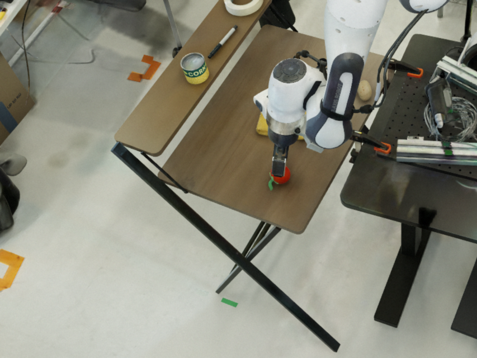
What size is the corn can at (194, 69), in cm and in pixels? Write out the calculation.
Real size ≈ 8.5 cm
Opposite edges: (189, 53), (199, 83)
Size in the image = √((199 − 189)² + (83 − 53)²) = 32 px
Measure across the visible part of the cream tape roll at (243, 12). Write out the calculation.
Real size ≈ 9.7 cm
Opposite edges: (225, 8), (259, 8)
Size in the image = 259 − 225 = 34 px
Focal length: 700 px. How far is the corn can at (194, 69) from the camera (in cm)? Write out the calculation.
Distance = focal length × real size / size in the image = 700 × 8.5 / 32 = 185.9 cm
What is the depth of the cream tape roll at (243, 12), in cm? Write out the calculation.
Distance = focal length × real size / size in the image = 700 × 9.7 / 34 = 199.7 cm
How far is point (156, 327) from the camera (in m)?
2.426
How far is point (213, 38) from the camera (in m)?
1.995
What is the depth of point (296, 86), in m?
1.468
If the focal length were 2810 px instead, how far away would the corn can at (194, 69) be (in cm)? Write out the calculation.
Distance = focal length × real size / size in the image = 2810 × 8.5 / 32 = 746.4 cm
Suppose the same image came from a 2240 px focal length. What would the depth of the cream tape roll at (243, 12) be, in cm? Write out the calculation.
Distance = focal length × real size / size in the image = 2240 × 9.7 / 34 = 639.1 cm
